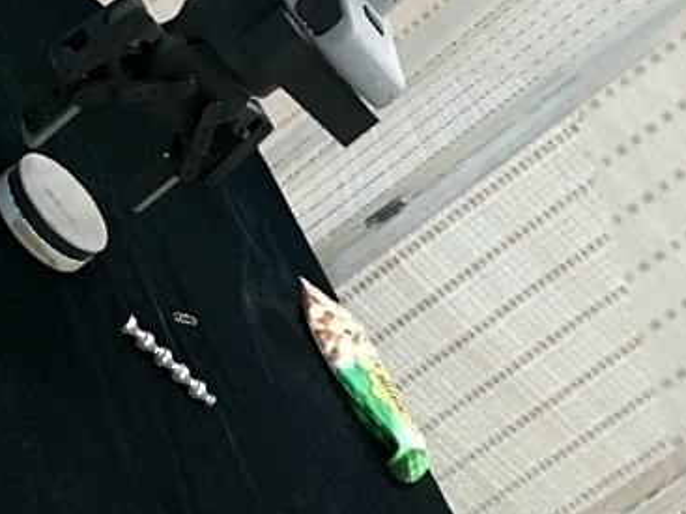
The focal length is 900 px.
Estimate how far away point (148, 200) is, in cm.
57.0
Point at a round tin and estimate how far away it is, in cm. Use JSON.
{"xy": [40, 232], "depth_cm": 51.3}
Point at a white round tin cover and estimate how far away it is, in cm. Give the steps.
Pixel: (45, 191)
Edges: (24, 155), (100, 250)
Span in pixels = √((100 - 24)² + (250 - 155)²) = 122 px
Physical span ≈ 7.3 cm
Distance = focal length × physical span / span in pixels = 900 × 7.3 / 122 = 53.9 cm
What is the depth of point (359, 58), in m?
0.443
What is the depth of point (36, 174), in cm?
53.2
